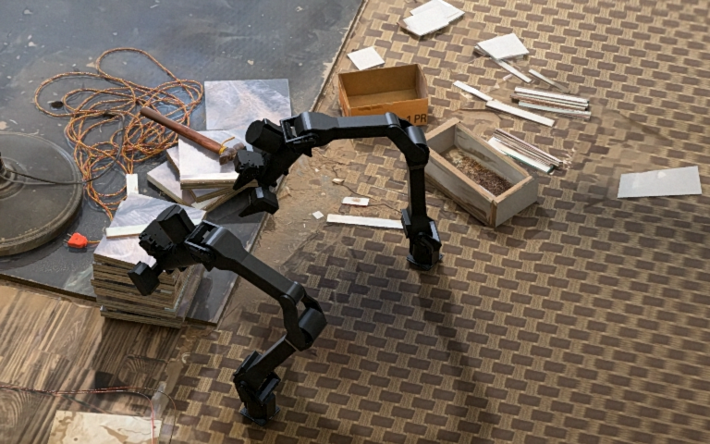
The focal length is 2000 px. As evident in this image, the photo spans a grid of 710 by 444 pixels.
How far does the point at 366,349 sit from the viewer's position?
14.864 feet

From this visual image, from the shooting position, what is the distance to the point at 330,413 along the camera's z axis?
4.389 m

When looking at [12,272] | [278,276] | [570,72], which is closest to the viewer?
[278,276]

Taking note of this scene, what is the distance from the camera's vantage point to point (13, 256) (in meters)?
4.700

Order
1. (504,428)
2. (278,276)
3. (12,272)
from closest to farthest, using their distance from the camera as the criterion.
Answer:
(278,276)
(504,428)
(12,272)

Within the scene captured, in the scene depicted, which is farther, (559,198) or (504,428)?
(559,198)

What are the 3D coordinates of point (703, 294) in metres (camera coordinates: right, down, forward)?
(0.812, 0.169, 4.673)

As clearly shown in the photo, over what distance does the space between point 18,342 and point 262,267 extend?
755 millimetres

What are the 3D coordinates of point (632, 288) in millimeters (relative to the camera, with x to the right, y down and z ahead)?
(650, 155, 4684)

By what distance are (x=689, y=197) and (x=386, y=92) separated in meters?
0.830

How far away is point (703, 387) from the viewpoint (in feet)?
14.644

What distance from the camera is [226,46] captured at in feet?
17.318

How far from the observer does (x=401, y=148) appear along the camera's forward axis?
4420 mm

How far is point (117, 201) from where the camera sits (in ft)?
15.895

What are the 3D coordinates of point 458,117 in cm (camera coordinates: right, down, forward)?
(26.3, -26.8, 511.9)

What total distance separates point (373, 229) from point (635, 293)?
0.643m

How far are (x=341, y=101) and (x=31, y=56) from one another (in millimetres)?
825

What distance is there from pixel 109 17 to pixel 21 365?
4.062 feet

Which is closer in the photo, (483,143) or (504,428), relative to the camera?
(504,428)

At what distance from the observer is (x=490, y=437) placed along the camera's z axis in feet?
14.261

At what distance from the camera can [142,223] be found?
451.9 centimetres

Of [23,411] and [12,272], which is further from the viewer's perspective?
[12,272]

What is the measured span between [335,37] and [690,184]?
3.400 feet
